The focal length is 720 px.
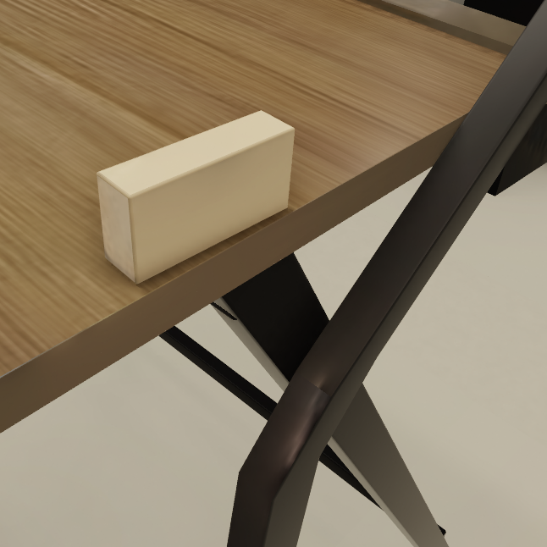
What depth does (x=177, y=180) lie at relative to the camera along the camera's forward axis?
0.630ft

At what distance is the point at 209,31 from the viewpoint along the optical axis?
1.140 feet

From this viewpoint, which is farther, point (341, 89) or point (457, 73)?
point (457, 73)

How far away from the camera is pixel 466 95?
1.025ft

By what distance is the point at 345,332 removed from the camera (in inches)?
11.35

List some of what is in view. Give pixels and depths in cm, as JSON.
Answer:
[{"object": "wooden block", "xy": [208, 188], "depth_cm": 20.2}]

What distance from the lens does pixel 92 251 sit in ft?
0.693

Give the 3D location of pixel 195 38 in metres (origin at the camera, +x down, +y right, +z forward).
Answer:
(-0.110, -0.037, 0.340)

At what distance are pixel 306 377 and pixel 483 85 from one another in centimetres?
15.2

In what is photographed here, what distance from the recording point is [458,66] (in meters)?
0.336

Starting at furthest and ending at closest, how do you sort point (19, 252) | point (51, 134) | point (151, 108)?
point (151, 108) > point (51, 134) > point (19, 252)

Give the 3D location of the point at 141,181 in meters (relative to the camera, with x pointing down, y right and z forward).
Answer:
(-0.024, -0.034, 0.189)

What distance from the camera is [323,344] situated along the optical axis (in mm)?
291

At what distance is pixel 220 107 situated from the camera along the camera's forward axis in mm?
287

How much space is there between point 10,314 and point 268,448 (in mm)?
137

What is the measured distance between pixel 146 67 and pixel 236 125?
114 mm

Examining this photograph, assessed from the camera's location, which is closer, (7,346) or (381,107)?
(7,346)

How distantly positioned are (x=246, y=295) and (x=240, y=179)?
0.151 ft
